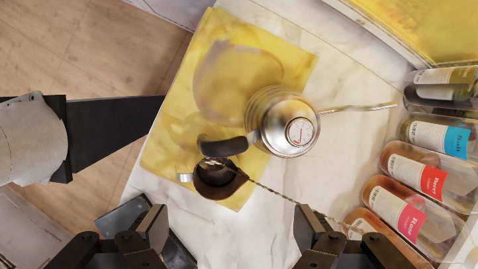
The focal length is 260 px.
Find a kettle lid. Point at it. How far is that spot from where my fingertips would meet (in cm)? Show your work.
Where the fingertips would meet: at (230, 218), depth ≈ 14.8 cm
Kettle lid: at (294, 124), depth ≈ 28.9 cm
Forward = object depth − fingertip depth = 28.9 − 14.8 = 14.1 cm
Right of the fingertips ≈ 7.1 cm
Down from the fingertips ≈ -4.7 cm
Total distance = √(forward² + right² + down²) = √(14.1² + 7.1² + (-4.7)²) = 16.5 cm
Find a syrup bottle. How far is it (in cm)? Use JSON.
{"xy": [436, 91], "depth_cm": 34.1}
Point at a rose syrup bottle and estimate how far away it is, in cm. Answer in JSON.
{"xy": [422, 214], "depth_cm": 27.9}
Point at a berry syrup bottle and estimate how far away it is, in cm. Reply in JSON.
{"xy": [467, 181], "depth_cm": 22.7}
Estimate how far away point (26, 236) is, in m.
1.01
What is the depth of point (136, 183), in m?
0.44
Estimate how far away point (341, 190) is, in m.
0.45
